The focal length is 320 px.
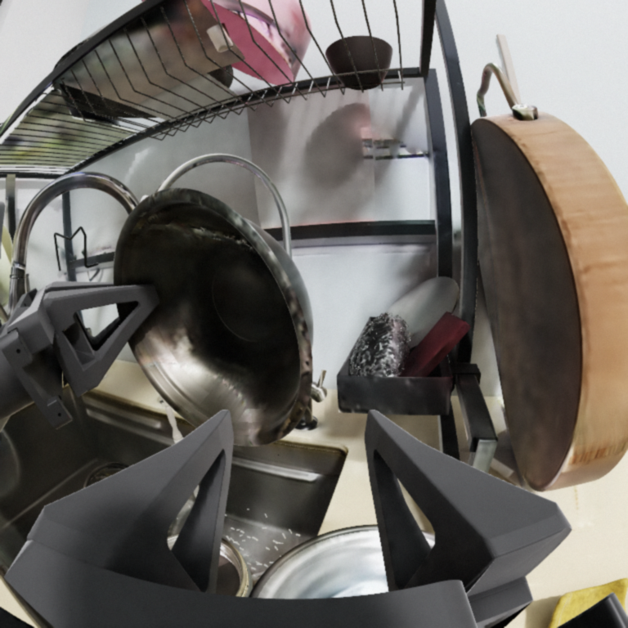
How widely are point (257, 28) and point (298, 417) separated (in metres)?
0.322

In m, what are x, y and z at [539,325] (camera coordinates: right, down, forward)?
(0.138, 0.007, 0.161)

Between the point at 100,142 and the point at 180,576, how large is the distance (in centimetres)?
70.0

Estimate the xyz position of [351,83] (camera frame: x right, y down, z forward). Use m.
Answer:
(0.045, -0.278, 0.311)

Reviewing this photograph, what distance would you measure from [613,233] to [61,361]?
0.299 metres

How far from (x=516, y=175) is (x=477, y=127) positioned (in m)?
0.081

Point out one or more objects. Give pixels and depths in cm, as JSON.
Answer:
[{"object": "steel wool scourer", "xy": [378, 343], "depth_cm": 27.7}, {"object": "metal bowl", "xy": [213, 340], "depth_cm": 23.2}, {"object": "chrome tap spout", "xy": [21, 286], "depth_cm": 32.8}, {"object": "black dish rack", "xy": [468, 301], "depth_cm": 24.8}]

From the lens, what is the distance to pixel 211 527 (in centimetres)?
7.7

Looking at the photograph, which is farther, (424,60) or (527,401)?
(424,60)

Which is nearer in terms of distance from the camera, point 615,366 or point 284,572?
point 615,366

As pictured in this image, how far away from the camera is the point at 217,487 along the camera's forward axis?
87 millimetres

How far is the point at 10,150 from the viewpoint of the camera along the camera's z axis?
12.86 inches

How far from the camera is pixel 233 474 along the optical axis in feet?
1.426

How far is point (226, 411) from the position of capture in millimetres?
103

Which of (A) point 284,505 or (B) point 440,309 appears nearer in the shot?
(B) point 440,309

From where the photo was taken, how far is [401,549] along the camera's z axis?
0.244 ft

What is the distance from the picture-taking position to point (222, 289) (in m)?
0.211

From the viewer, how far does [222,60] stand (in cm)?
29.4
